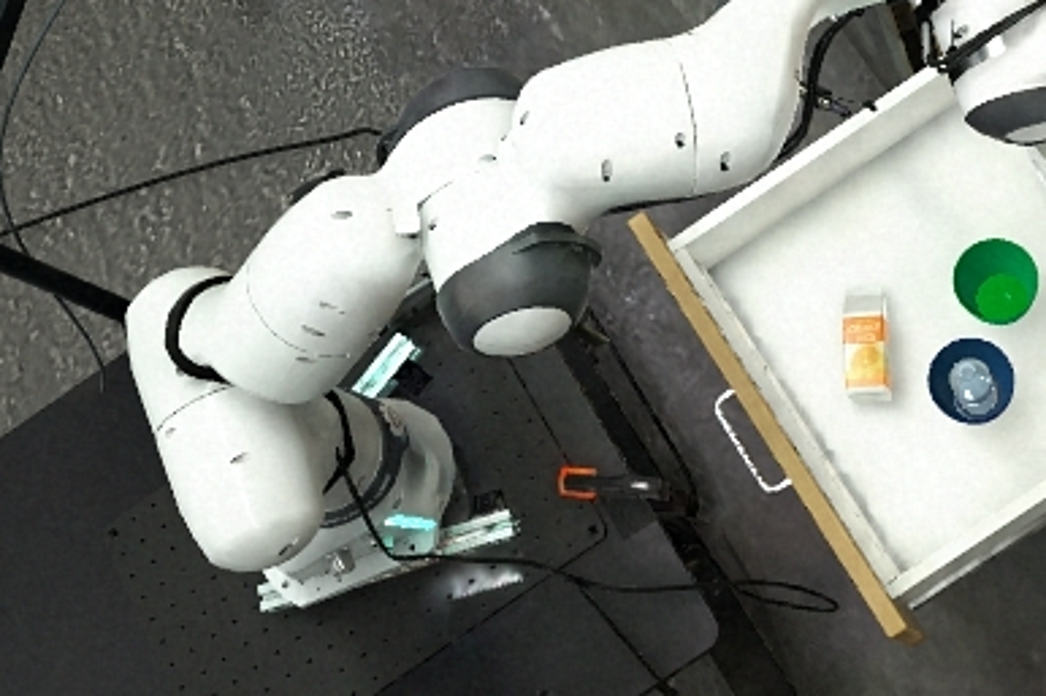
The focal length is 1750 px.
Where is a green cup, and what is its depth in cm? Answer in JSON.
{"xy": [1001, 293], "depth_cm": 167.6}
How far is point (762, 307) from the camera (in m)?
1.737
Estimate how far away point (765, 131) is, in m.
1.174
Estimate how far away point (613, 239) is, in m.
2.573
